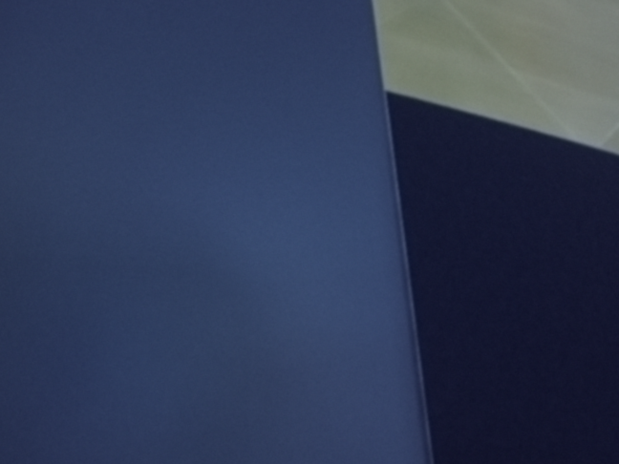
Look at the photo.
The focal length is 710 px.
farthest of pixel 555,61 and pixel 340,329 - Pixel 555,61.
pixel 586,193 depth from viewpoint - 45 cm.
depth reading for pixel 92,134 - 10 cm.
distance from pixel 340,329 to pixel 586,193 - 39 cm.
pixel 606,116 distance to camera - 136 cm.
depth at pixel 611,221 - 45 cm.
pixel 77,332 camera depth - 9 cm.
